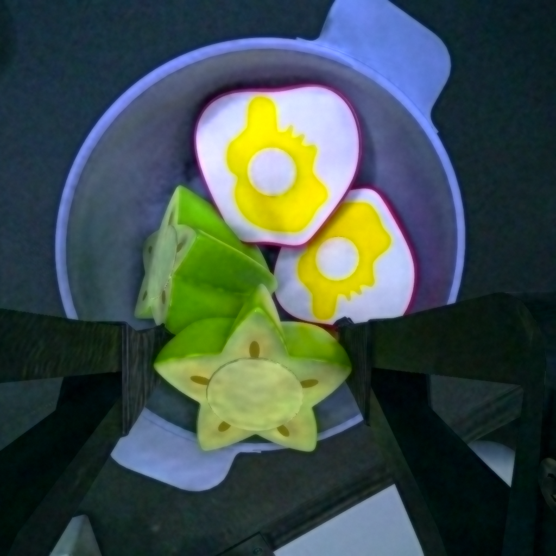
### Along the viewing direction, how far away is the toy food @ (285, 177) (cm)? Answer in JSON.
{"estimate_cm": 13.4}

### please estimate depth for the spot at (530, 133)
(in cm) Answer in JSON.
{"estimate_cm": 17.9}

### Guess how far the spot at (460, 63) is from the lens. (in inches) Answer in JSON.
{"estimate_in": 6.6}

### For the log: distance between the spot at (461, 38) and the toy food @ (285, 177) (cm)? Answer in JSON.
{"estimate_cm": 10.4}

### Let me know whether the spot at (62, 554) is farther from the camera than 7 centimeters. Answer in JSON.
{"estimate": true}

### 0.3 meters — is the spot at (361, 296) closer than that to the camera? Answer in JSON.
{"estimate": true}

